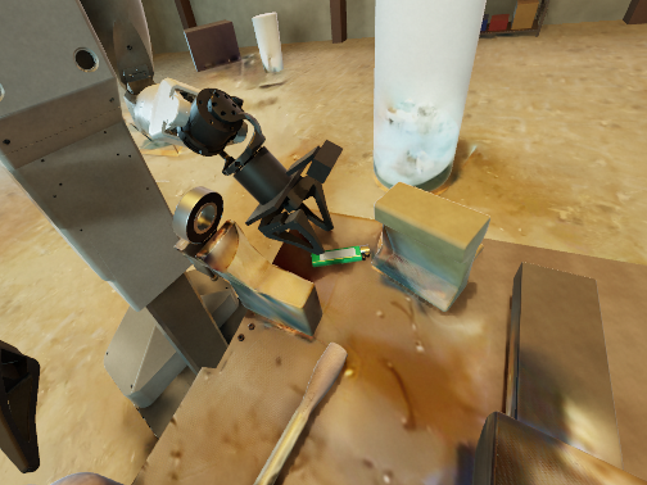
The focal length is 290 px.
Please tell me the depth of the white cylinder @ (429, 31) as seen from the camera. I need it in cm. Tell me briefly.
It's 124.2 cm away.

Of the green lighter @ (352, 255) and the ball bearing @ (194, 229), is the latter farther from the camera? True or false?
False.

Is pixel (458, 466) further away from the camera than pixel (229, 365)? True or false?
False.

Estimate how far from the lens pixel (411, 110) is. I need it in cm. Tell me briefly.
I'd estimate 152.4 cm.

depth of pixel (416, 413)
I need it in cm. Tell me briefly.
It's 32.8 cm away.

